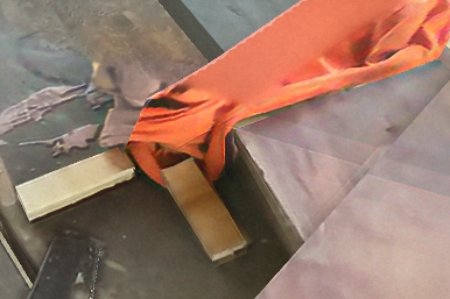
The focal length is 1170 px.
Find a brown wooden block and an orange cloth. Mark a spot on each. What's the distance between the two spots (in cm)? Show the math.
Brown wooden block: pixel (192, 184), depth: about 79.8 cm
Orange cloth: pixel (209, 98), depth: about 81.5 cm
Offset in the image plane: about 6.2 cm
Depth offset = 81.5 - 79.8 = 1.7 cm
Straight-line distance = sqrt(offset in the image plane^2 + depth offset^2) = sqrt(6.2^2 + 1.7^2) = 6.4 cm
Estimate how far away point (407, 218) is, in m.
0.73
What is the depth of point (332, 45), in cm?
83.7
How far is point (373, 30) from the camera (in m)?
0.85
